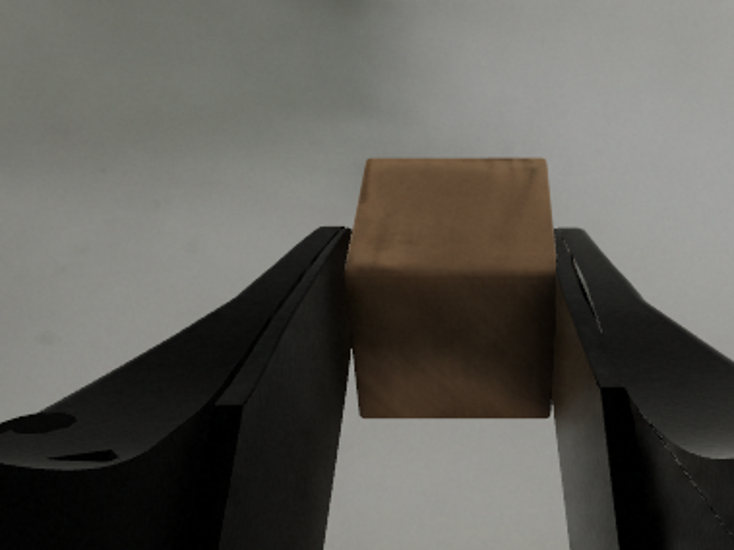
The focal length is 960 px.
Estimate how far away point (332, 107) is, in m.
0.21
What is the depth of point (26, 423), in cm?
8.0
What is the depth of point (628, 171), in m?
0.22
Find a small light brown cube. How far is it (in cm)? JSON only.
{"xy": [454, 287], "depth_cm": 13.1}
